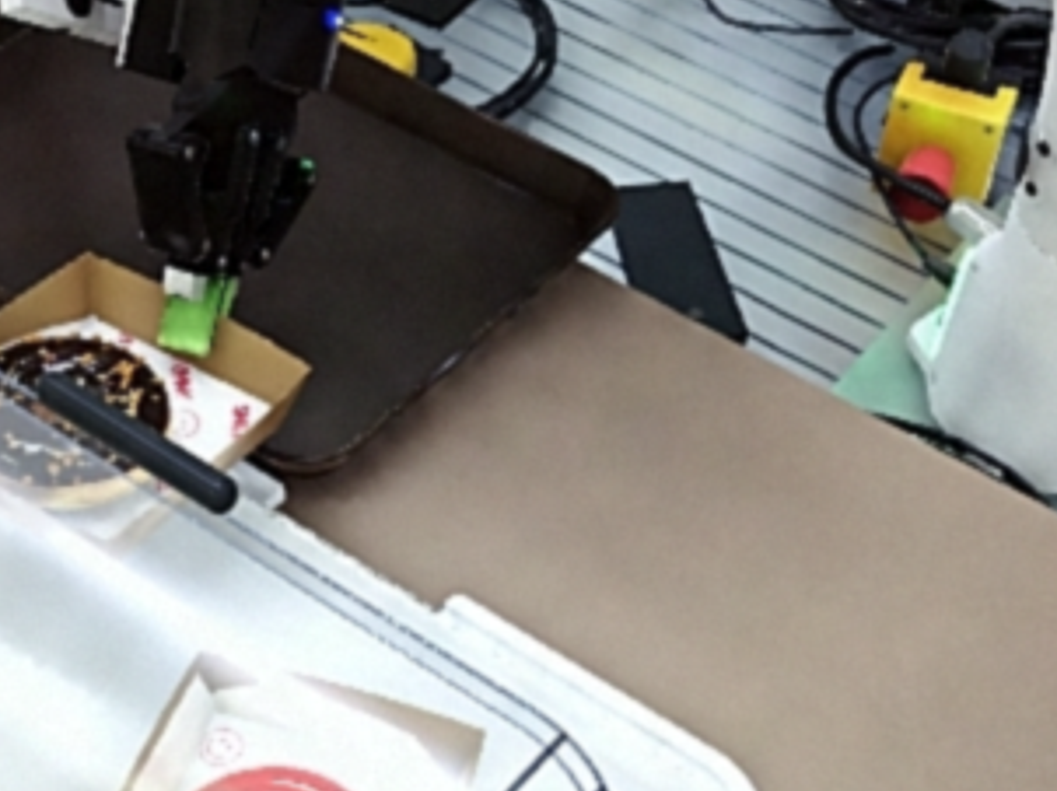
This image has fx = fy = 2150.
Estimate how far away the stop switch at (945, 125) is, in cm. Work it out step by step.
True size ≈ 10.0 cm
Opposite edges: (926, 184), (977, 32)
Apparent size = sqrt((977 - 926)^2 + (184 - 32)^2) = 160 px
Depth = focal length * true size / apparent size = 2150 * 10.0 / 160 = 134.4 cm
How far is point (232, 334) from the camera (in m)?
0.976
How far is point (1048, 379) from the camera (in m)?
1.168
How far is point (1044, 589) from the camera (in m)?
1.011
